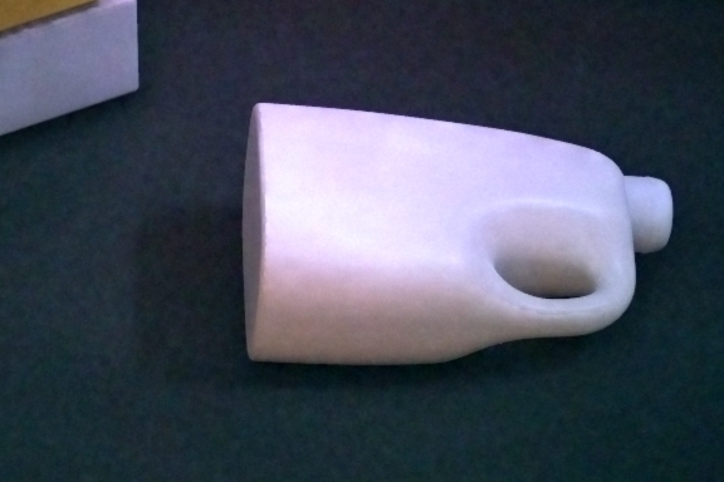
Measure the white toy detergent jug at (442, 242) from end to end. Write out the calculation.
Real size ≈ 6.2 cm
Edge pixels: (242, 231), (634, 254)
Apparent size = sqrt((634 - 242)^2 + (254 - 231)^2) = 393 px
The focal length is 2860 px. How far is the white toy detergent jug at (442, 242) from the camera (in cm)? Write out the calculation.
Depth = focal length * real size / apparent size = 2860 * 6.2 / 393 = 45.1 cm
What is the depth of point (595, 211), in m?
0.45
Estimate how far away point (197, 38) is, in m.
0.52
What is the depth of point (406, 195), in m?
0.44
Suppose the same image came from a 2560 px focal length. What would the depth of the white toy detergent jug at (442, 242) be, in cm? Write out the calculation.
Depth = focal length * real size / apparent size = 2560 * 6.2 / 393 = 40.4 cm
